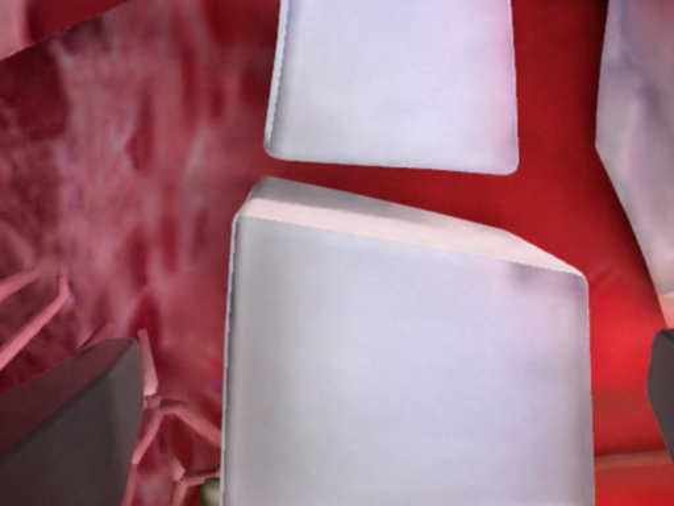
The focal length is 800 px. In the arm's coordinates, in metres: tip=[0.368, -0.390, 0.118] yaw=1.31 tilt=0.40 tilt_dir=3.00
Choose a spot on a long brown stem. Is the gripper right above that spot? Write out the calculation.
Long brown stem: at (664, 456)
Spot straight below the gripper: (389, 342)
Error right in the image ≈ 0.049 m
Error up in the image ≈ -0.022 m
Image right, in the arm's axes = (cos(yaw), sin(yaw)) = (cos(1.31), sin(1.31)) = (0.258, 0.966)
Image up, in the arm's axes = (-sin(yaw), cos(yaw)) = (-0.966, 0.258)
Move = error right * image right + error up * image up = 0.049 * (0.258, 0.966) + (-0.022) * (-0.966, 0.258) = (0.034, 0.042) m
New position = tip + move = (0.368, -0.390) + (0.034, 0.042) = (0.402, -0.348) m
Length of the move = sqrt(0.034^2 + 0.042^2) = 0.054 m
Lined up (within 0.02 m)? 0.054 >= 0.02, so no
